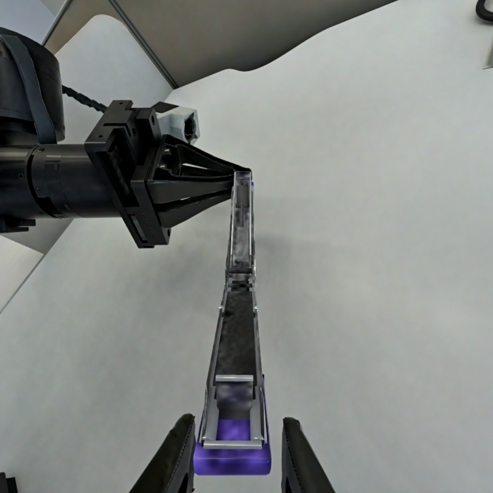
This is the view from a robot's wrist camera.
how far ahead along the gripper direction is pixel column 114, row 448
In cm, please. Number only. 8.9
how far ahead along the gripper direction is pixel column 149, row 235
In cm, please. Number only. 13.4
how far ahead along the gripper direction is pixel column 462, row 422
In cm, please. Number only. 3.1
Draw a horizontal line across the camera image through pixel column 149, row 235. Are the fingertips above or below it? Below
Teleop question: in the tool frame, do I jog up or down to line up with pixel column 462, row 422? down
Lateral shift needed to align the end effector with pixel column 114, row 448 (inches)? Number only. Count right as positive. -4.5
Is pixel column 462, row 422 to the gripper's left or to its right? right
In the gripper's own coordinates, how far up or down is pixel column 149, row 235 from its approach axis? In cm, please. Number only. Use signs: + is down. -3.1
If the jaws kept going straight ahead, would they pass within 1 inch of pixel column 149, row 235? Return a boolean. False
